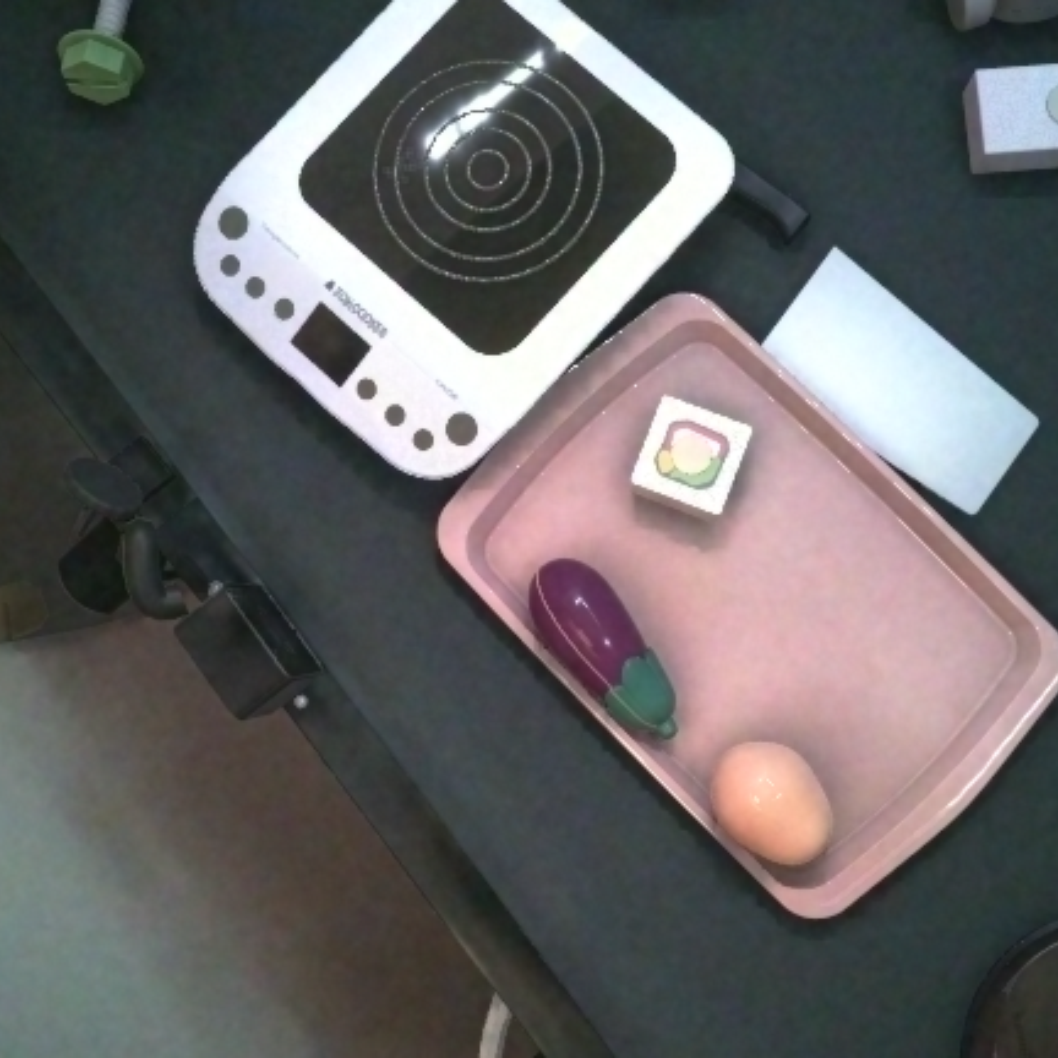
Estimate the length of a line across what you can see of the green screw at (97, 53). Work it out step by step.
True size ≈ 2.9 cm
Endpoints: (61, 60), (131, 47)
Size in pixels = √((131 − 61)² + (60 − 47)²) = 71 px
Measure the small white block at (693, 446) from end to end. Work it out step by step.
True size ≈ 3.9 cm
Endpoints: (672, 506), (707, 411)
Size in pixels = √((707 − 672)² + (506 − 411)²) = 101 px
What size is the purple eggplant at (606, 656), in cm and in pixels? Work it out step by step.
True size ≈ 8.1 cm
Endpoints: (544, 563), (661, 739)
Size in pixels = √((661 − 544)² + (739 − 563)²) = 211 px
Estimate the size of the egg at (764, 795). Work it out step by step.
True size ≈ 4.8 cm
Endpoints: (739, 745), (799, 864)
Size in pixels = √((799 − 739)² + (864 − 745)²) = 133 px
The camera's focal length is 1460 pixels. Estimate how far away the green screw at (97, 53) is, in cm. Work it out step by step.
Depth = focal length × true size / size in pixels = 1460 × 2.9 / 71 = 59.6 cm
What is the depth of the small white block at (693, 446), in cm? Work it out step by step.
Depth = focal length × true size / size in pixels = 1460 × 3.9 / 101 = 56.4 cm
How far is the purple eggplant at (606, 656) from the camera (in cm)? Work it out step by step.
Depth = focal length × true size / size in pixels = 1460 × 8.1 / 211 = 56.0 cm
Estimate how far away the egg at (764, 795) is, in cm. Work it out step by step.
Depth = focal length × true size / size in pixels = 1460 × 4.8 / 133 = 52.7 cm
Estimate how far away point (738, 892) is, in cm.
56.4
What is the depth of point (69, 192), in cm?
61.9
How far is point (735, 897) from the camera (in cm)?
56.4
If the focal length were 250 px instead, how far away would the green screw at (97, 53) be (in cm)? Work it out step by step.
Depth = focal length × true size / size in pixels = 250 × 2.9 / 71 = 10.2 cm
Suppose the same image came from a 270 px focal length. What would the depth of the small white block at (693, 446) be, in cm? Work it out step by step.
Depth = focal length × true size / size in pixels = 270 × 3.9 / 101 = 10.4 cm
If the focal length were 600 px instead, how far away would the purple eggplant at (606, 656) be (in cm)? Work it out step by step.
Depth = focal length × true size / size in pixels = 600 × 8.1 / 211 = 23.0 cm
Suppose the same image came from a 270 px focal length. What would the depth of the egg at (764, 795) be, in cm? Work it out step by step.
Depth = focal length × true size / size in pixels = 270 × 4.8 / 133 = 9.7 cm
